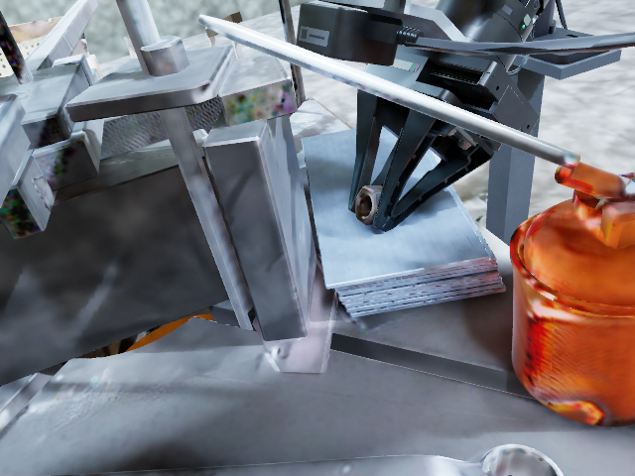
the hex nut at [368, 194] depth from viewpoint: 304 mm
Euclidean point [386, 287]–the grey plate at [462, 208]: 81 mm
the orange oil can at [560, 291]/point [358, 104] farther from lens: Point [358, 104]
